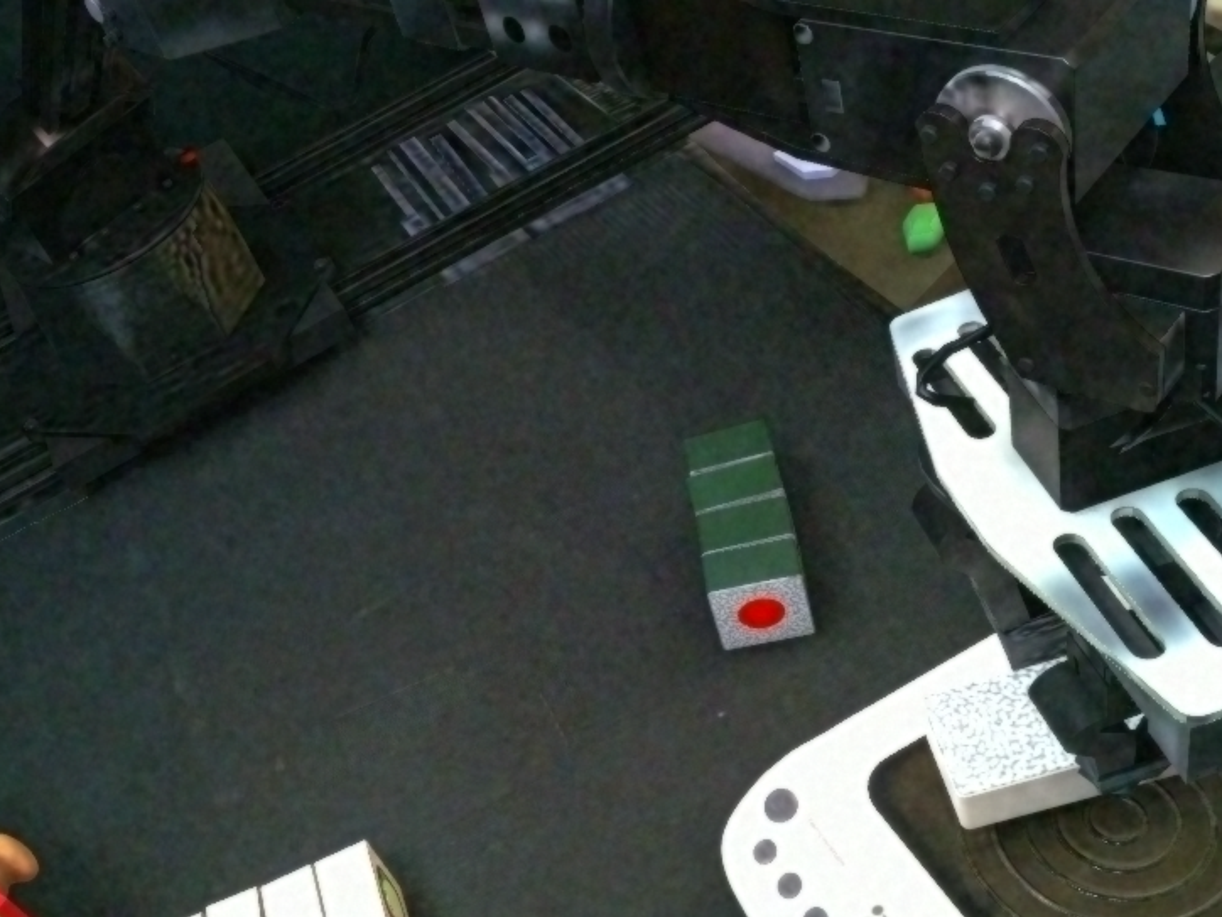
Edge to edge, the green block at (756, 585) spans 0.04 metres.
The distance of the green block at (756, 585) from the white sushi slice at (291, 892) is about 0.21 metres.
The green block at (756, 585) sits 0.52 metres from the camera.
